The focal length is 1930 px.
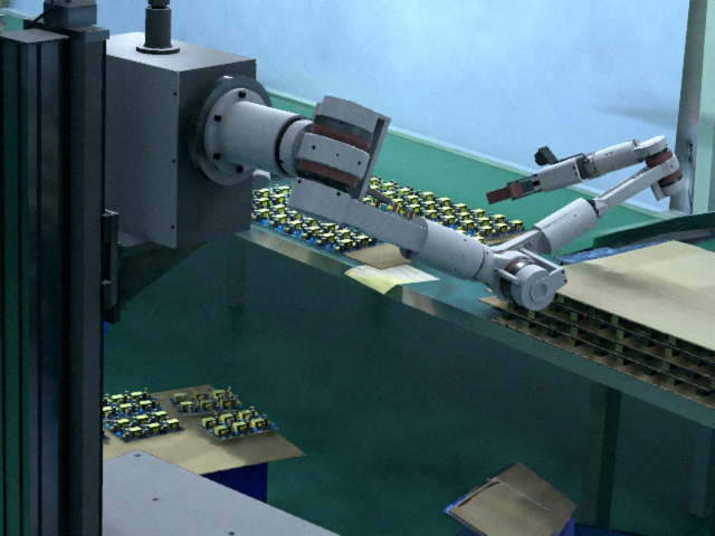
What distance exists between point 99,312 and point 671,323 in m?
0.881

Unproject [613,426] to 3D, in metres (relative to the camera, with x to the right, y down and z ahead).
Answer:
(0.471, 0.290, 3.552)

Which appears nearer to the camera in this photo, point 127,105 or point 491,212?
point 127,105

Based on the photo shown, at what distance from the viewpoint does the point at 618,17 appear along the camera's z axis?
3.987 metres

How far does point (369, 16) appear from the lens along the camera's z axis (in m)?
4.584

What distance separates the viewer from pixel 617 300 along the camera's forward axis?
3.097 metres

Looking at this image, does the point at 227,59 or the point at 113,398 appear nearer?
the point at 227,59

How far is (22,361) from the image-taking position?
9.492 feet

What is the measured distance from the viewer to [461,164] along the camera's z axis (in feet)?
14.114

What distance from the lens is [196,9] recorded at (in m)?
5.112

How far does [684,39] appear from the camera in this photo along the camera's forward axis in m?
3.863

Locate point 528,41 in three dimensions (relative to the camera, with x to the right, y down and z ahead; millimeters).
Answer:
(372, -490, 4194)

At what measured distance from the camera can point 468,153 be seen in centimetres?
435.4

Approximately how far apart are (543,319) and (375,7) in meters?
1.545

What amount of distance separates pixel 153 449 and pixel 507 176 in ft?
3.341

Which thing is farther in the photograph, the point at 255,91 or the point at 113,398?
the point at 113,398

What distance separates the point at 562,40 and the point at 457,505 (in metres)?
1.300

